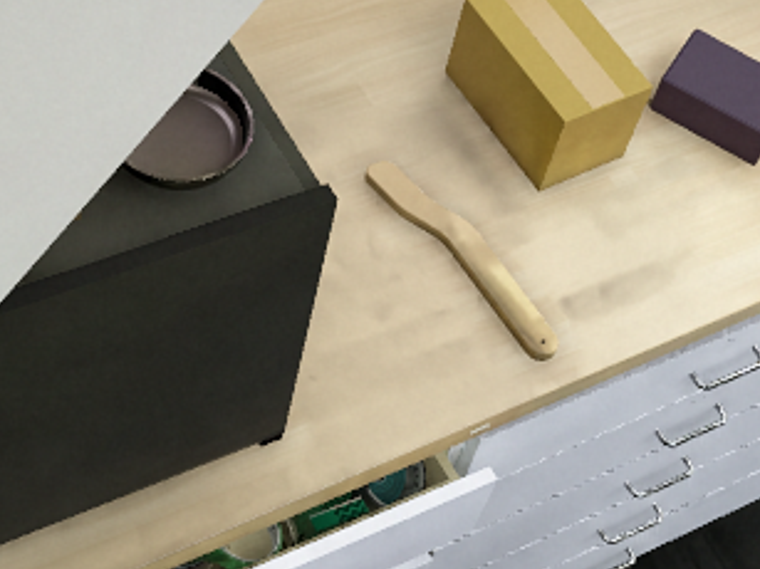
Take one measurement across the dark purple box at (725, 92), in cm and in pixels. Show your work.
Actual size: about 12.3 cm
Endpoints: (701, 138), (747, 54)
Apparent size = sqrt((747 - 701)^2 + (138 - 54)^2) = 96 px
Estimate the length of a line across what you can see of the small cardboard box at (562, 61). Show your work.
Actual size: about 18.2 cm
Endpoints: (485, 122), (605, 29)
Apparent size = sqrt((605 - 485)^2 + (122 - 29)^2) = 152 px
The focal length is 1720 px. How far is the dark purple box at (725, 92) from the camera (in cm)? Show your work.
Distance = focal length * actual size / apparent size = 1720 * 12.3 / 96 = 220.4 cm
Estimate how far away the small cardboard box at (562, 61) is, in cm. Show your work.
Distance = focal length * actual size / apparent size = 1720 * 18.2 / 152 = 205.9 cm
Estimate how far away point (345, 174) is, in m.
2.063
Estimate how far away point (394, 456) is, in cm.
189.3
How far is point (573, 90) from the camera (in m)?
2.015
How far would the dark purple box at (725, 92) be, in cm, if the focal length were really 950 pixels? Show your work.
Distance = focal length * actual size / apparent size = 950 * 12.3 / 96 = 121.7 cm
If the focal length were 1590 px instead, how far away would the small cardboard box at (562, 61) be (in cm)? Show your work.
Distance = focal length * actual size / apparent size = 1590 * 18.2 / 152 = 190.4 cm
